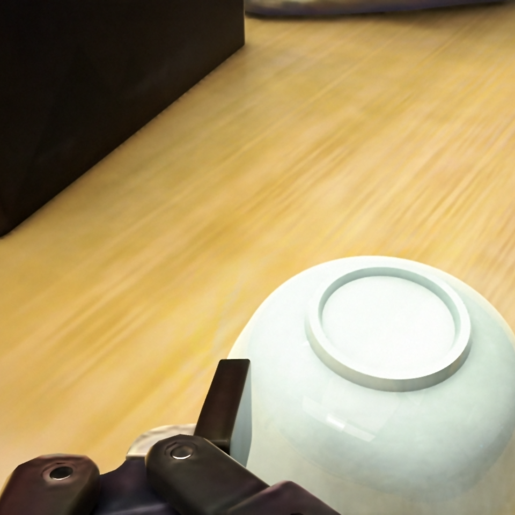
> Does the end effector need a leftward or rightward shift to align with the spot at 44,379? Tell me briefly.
The answer is left.
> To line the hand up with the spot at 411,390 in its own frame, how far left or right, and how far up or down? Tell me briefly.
Move 0.003 meters to the right and 0.023 meters down.
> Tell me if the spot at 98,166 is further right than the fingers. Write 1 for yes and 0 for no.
0
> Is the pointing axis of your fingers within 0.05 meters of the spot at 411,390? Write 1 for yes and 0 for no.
1
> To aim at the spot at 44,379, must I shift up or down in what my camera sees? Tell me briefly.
In the picture, down.
